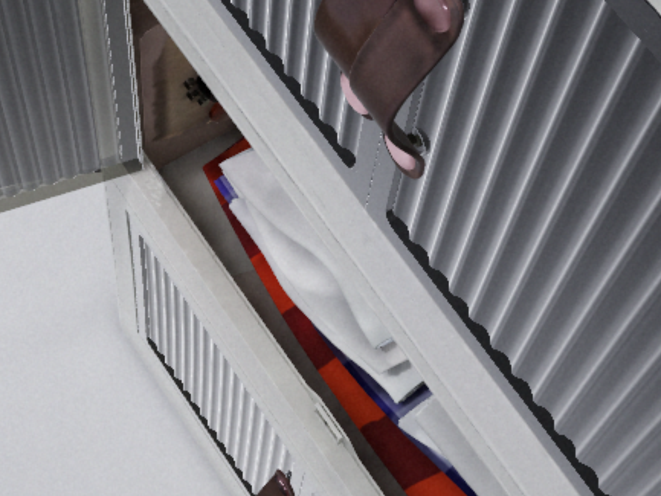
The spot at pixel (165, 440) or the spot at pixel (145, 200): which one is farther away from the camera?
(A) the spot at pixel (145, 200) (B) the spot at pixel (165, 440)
B
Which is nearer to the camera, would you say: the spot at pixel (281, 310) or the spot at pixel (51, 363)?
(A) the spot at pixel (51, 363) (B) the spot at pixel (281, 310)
B
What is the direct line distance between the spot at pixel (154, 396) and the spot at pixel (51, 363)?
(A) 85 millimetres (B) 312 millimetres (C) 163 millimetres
A
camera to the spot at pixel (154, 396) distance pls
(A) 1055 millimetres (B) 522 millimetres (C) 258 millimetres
A
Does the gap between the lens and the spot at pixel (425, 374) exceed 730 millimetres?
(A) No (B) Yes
A
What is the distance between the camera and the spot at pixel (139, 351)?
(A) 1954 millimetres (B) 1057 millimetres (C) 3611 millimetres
B
